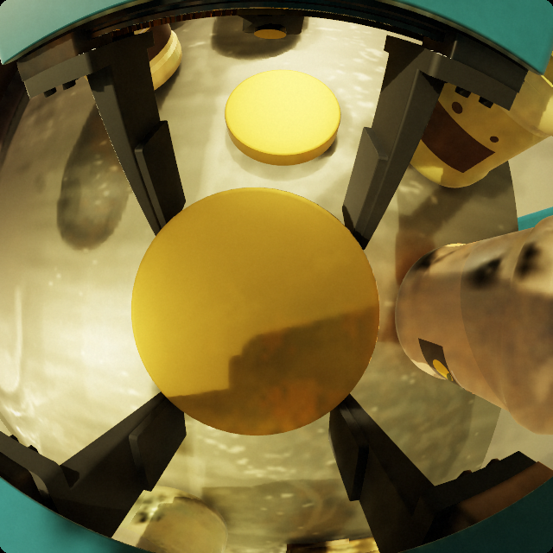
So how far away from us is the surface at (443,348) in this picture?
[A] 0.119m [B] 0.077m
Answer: [A] 0.119m
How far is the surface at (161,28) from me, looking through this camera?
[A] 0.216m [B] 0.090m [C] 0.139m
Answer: [C] 0.139m
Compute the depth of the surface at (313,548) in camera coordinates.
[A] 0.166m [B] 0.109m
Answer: [A] 0.166m
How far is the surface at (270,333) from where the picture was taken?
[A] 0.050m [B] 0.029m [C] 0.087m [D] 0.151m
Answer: [C] 0.087m
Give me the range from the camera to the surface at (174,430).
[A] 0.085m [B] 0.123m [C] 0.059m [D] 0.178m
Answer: [A] 0.085m
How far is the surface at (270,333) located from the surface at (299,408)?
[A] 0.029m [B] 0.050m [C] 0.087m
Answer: [A] 0.029m
